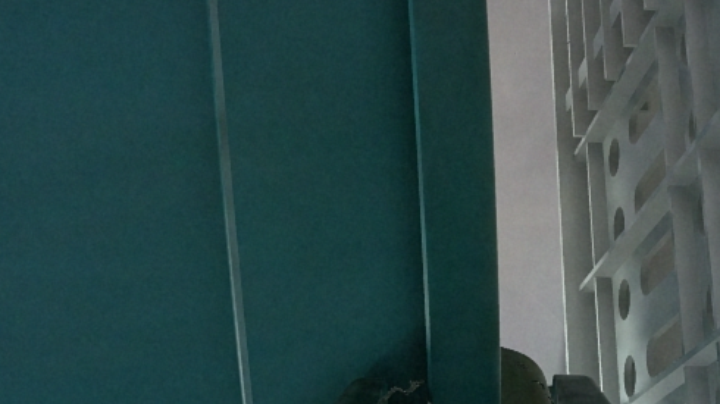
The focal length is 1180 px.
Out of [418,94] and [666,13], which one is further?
[666,13]

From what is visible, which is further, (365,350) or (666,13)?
(666,13)

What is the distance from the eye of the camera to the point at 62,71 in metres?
0.094

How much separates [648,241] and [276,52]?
0.619 feet

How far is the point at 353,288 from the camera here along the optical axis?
97 millimetres

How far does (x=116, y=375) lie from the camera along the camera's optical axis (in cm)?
10.1

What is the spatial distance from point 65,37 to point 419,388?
0.133 feet

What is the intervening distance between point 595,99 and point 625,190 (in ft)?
0.080

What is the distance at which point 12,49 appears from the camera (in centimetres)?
9.4

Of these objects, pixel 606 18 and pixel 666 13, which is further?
pixel 606 18

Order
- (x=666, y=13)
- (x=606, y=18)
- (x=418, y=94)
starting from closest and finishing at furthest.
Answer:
(x=418, y=94) → (x=666, y=13) → (x=606, y=18)

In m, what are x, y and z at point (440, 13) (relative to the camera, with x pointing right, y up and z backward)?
(0.006, 0.014, -0.087)

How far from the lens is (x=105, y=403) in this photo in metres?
0.102

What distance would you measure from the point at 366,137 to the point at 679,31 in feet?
0.567

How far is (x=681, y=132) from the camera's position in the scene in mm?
244

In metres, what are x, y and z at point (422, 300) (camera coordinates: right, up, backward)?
(0.005, -0.008, -0.097)

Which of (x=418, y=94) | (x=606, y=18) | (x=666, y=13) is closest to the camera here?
(x=418, y=94)

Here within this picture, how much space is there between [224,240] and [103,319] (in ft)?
0.041

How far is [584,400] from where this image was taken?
8.9 cm

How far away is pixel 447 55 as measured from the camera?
0.286ft

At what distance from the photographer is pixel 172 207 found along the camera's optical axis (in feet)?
0.316

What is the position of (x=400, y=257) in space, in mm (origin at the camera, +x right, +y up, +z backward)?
(3, -5, -96)

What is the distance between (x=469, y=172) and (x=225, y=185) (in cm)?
2.0
